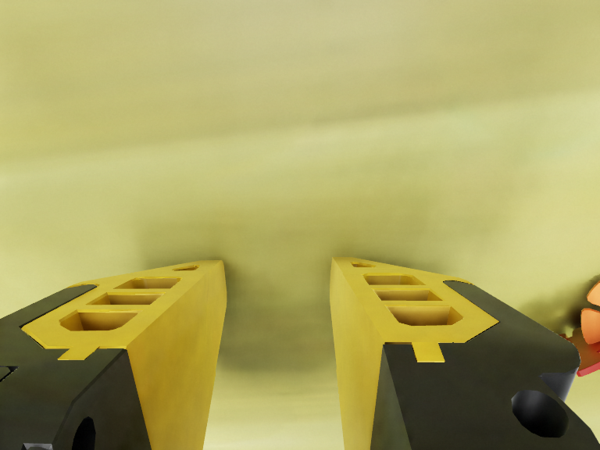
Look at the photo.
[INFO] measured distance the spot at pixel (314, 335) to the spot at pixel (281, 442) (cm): 9.6
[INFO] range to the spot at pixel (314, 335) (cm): 14.6
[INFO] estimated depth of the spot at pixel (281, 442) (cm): 21.4
